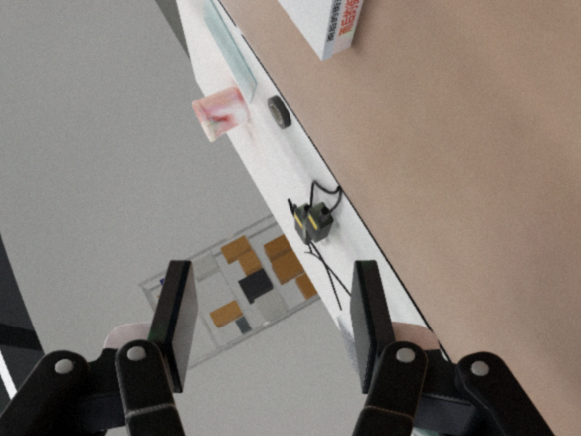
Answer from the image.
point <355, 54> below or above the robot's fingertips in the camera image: above
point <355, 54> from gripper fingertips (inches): 14.7
